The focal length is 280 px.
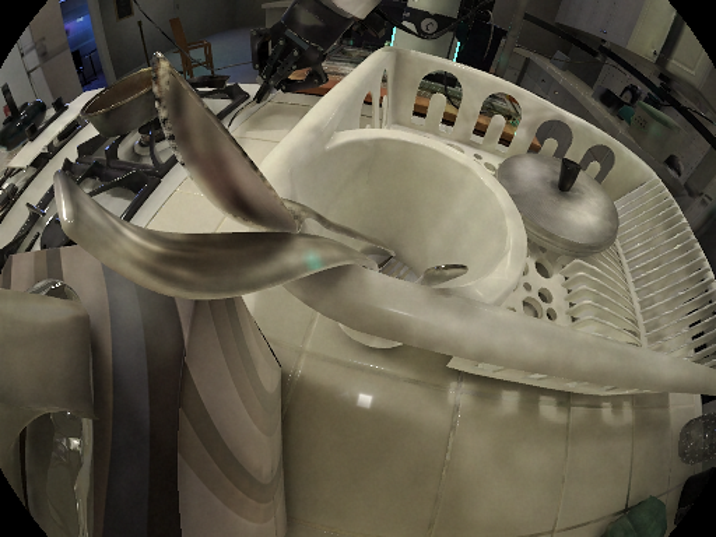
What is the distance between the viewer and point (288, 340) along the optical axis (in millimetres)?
183

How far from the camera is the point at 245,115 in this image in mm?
349

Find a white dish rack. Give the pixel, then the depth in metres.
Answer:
(446, 186), 0.154 metres

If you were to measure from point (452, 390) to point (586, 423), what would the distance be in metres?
0.14

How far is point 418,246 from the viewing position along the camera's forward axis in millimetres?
195

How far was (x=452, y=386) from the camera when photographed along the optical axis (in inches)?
6.96

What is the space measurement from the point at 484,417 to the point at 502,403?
0.02m

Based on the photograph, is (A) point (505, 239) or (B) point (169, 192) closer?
(A) point (505, 239)

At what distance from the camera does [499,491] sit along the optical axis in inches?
5.27

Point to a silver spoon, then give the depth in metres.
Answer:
(225, 190), 0.049 metres

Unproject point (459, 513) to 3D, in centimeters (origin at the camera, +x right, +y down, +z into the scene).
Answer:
(6.6, 15.9, 12.6)

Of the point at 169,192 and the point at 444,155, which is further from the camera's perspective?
the point at 169,192

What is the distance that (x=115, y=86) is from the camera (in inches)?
11.11

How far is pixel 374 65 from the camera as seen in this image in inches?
8.01

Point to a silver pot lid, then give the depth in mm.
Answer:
[582,210], 214 mm

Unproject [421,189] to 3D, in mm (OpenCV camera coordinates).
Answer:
(39, -48, 165)

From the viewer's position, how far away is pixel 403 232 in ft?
0.64

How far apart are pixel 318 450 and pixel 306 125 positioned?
0.18 meters

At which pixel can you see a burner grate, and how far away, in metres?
(109,162), 0.272 metres

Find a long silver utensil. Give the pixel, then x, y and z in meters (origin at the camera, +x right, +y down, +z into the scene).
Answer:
[251,260], at (-0.018, -0.001, 0.046)

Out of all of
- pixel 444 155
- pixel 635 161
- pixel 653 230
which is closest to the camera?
pixel 444 155

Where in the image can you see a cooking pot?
[137, 99]

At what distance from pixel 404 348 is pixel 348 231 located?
0.336 ft
